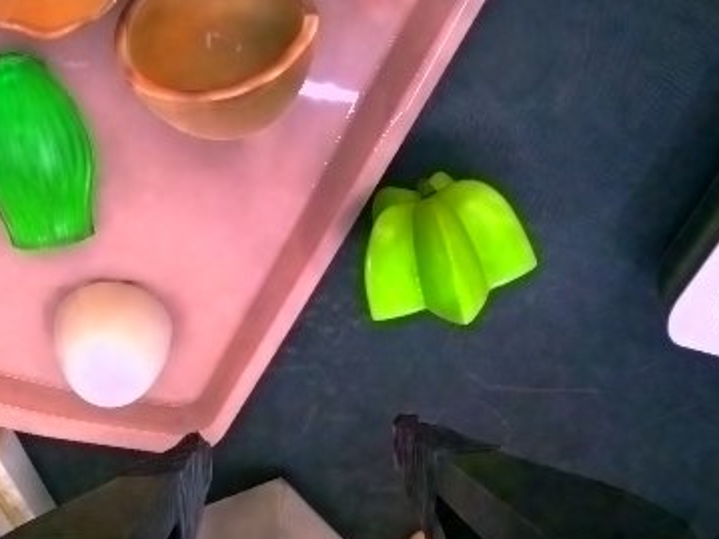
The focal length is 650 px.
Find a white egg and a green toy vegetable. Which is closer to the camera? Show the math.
White egg: pixel (93, 325), depth ~ 18.6 cm
Green toy vegetable: pixel (45, 185), depth ~ 15.9 cm
Comparison: 15.9 < 18.6
Closer to the camera: green toy vegetable
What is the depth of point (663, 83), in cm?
17.3
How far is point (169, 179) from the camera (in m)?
0.175
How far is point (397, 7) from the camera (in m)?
0.149
